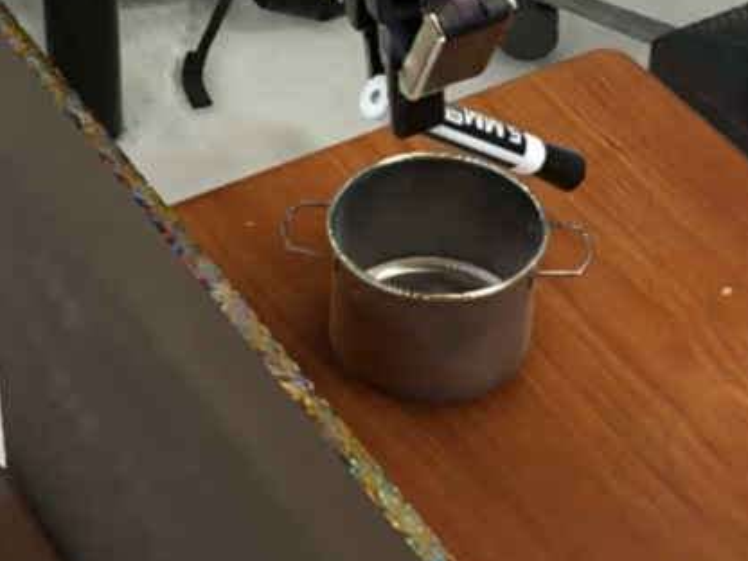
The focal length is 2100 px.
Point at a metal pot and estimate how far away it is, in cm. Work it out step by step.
Pixel: (450, 222)
Endpoints: (393, 156), (505, 380)
Size in pixels = √((505 - 393)² + (380 - 156)²) = 250 px
Physical size ≈ 11.2 cm
Depth = focal length · physical size / size in pixels = 2100 · 11.2 / 250 = 94.1 cm
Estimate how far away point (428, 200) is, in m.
0.966
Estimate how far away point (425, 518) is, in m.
0.867
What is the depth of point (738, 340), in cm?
96.8
